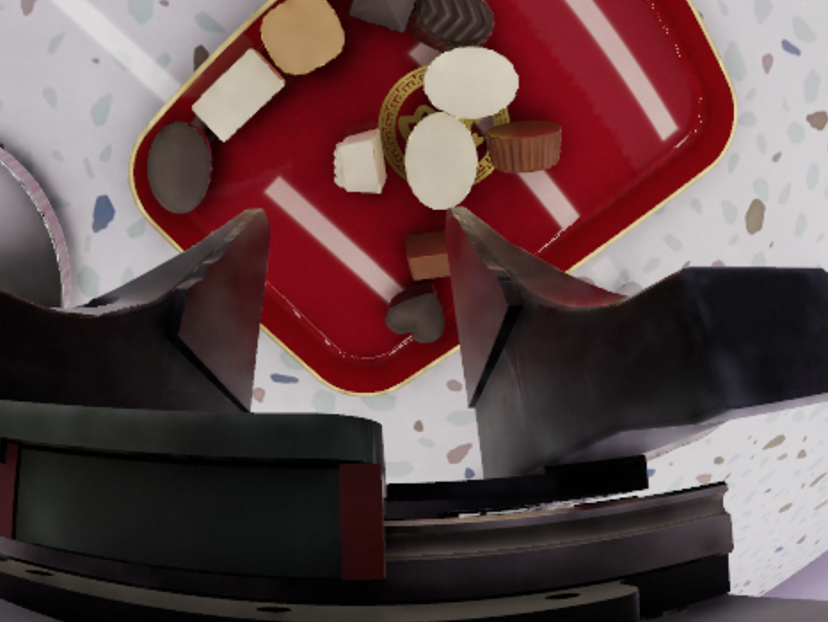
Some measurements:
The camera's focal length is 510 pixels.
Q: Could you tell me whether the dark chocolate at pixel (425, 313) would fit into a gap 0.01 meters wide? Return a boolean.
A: false
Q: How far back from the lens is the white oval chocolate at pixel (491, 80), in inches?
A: The white oval chocolate at pixel (491, 80) sits about 6.9 inches away.
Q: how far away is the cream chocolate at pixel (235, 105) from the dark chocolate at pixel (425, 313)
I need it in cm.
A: It comes to 12.4 centimeters.
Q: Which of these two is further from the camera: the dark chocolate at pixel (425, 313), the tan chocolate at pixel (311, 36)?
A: My answer is the dark chocolate.
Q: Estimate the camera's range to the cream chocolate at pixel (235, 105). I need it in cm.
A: About 18.6 centimeters from the camera.
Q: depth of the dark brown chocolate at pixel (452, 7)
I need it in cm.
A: Roughly 16.4 centimeters.
